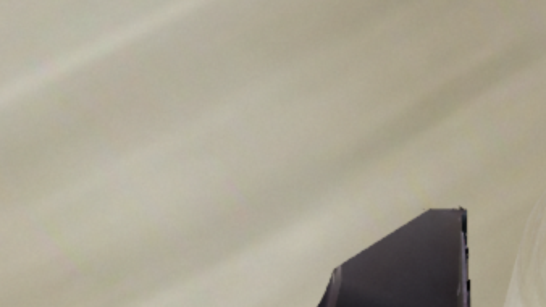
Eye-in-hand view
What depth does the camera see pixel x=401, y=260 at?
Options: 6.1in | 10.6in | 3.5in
3.5in

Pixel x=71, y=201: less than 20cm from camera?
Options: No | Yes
No

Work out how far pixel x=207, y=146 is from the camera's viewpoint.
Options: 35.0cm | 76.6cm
35.0cm

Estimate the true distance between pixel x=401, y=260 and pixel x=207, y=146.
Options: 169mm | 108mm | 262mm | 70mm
262mm

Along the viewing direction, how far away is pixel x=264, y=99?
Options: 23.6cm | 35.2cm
35.2cm

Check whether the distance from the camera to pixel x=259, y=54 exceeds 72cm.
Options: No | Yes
No

